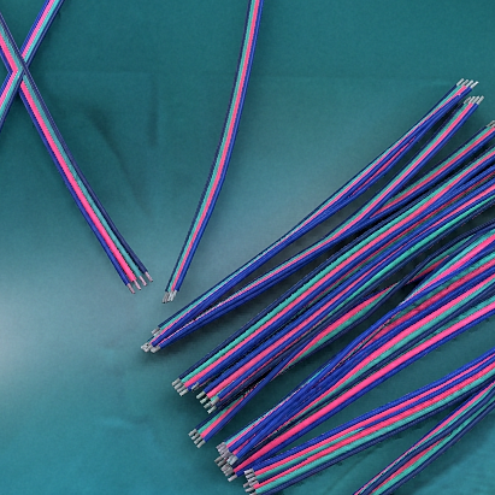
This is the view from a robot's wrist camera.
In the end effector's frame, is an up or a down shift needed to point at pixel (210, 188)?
down
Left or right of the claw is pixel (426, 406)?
right
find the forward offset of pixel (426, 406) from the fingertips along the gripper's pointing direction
7.4 centimetres
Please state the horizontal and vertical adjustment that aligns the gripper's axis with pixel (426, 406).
4.2 centimetres right and 4.7 centimetres down
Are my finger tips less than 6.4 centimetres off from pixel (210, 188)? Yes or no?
no
